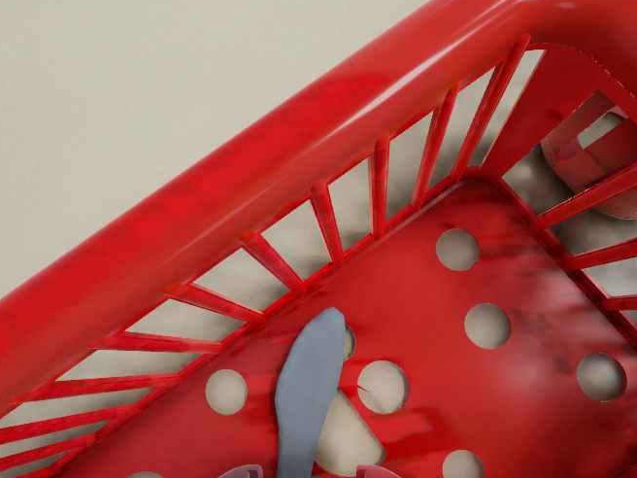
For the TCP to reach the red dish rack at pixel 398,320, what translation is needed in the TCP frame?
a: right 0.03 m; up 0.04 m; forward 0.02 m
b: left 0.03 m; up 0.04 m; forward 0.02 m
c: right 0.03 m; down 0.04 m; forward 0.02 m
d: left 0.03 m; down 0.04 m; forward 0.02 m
a
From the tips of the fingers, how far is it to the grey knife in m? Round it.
0.02 m
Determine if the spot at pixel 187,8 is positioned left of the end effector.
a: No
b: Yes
b
